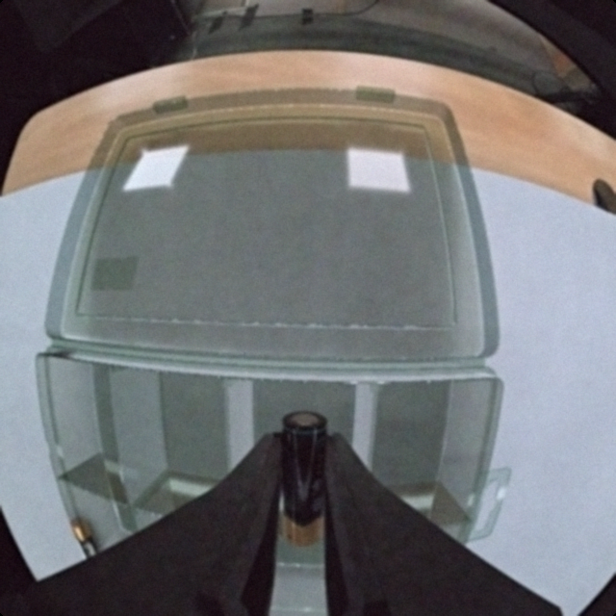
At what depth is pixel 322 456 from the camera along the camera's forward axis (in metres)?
0.082

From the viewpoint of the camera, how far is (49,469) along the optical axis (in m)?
0.135

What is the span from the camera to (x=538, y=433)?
0.128 metres

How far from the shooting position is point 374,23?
32.61 inches

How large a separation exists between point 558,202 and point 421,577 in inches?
7.86

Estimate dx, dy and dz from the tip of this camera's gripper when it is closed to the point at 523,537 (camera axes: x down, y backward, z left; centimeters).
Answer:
(11.7, -3.7, -15.3)

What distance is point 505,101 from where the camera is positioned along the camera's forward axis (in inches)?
5.98

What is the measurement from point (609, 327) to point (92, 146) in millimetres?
388

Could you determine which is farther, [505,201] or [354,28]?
[354,28]

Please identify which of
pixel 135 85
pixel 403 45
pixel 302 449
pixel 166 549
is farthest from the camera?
pixel 403 45

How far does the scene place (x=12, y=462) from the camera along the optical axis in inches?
5.37

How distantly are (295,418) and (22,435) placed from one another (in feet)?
0.741

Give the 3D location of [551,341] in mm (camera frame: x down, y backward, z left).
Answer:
(19, -129, -137)

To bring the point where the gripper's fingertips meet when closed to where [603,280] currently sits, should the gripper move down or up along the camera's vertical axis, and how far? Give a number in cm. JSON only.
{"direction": "up", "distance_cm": 6.3}

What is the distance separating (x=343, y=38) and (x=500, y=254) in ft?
4.082

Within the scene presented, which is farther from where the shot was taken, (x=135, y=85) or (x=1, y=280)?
(x=135, y=85)

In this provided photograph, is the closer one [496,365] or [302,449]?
[302,449]

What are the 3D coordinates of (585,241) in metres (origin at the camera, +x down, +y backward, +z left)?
(-0.043, -0.129, -0.177)

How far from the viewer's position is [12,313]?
138 millimetres

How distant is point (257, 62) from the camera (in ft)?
0.515

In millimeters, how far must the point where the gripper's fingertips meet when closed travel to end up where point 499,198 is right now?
153

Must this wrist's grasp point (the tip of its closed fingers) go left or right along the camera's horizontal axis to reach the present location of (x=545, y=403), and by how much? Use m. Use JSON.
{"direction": "right", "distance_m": 0.139}

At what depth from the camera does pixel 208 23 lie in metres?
0.842

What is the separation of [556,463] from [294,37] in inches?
54.55

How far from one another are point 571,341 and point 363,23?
1.397m

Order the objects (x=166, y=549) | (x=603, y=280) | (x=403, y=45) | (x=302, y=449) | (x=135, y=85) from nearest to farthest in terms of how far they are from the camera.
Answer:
(x=166, y=549) < (x=302, y=449) < (x=603, y=280) < (x=135, y=85) < (x=403, y=45)

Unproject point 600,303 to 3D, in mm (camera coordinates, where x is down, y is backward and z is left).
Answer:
(-3, -128, -189)
